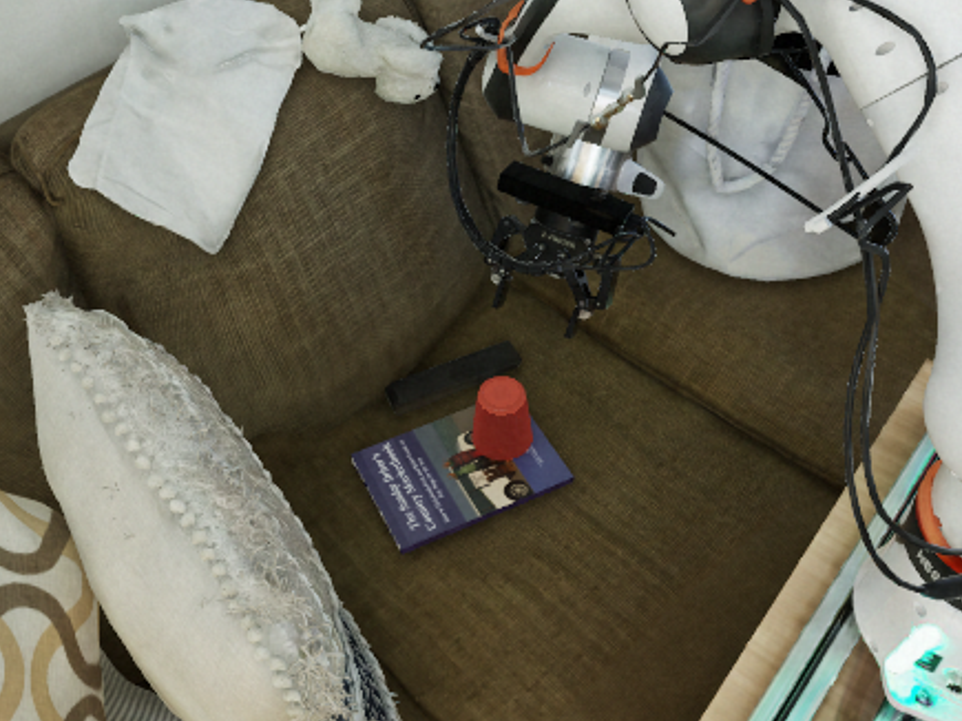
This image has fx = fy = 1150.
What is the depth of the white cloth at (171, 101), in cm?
124.9
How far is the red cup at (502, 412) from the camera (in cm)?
141.0
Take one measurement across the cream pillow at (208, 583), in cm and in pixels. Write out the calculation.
True size ≈ 18.9 cm
Edge pixels: (117, 633), (305, 530)
Apparent size = √((305 - 117)² + (633 - 530)²) = 214 px
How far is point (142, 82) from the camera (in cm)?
128.9
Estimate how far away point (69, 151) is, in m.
1.240
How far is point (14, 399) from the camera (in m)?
1.183
